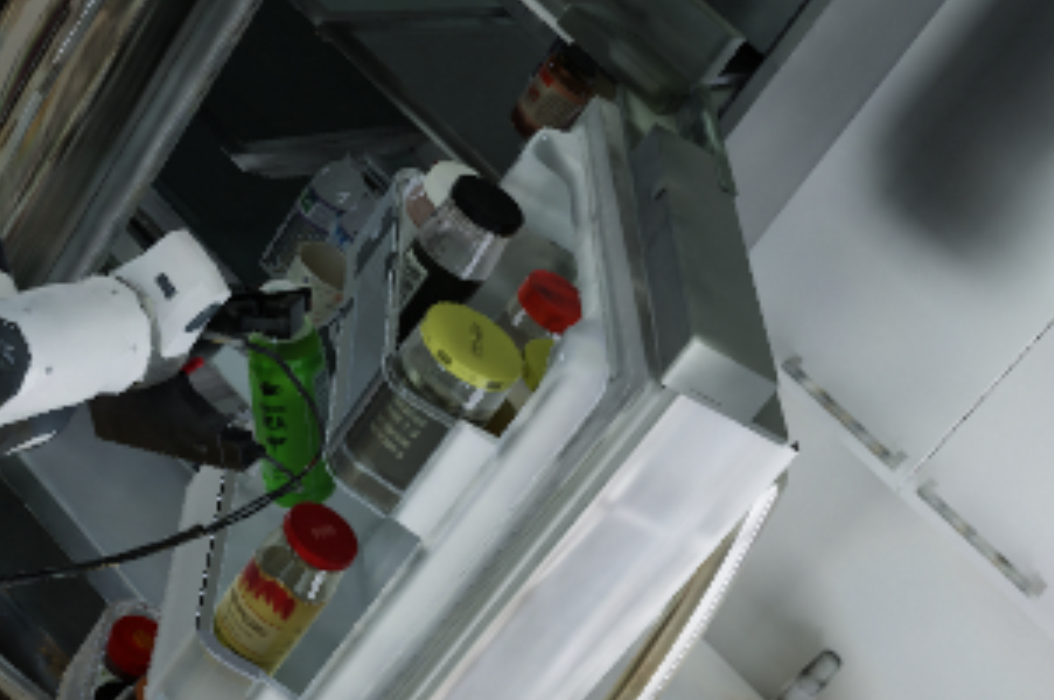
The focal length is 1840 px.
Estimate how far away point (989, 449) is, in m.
2.004
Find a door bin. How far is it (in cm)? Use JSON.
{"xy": [421, 467], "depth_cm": 131.8}
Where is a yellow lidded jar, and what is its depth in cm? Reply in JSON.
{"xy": [407, 369], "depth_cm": 131.7}
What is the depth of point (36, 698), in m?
1.961
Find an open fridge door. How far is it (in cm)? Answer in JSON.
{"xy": [656, 334], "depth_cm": 126.4}
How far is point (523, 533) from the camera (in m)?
1.288
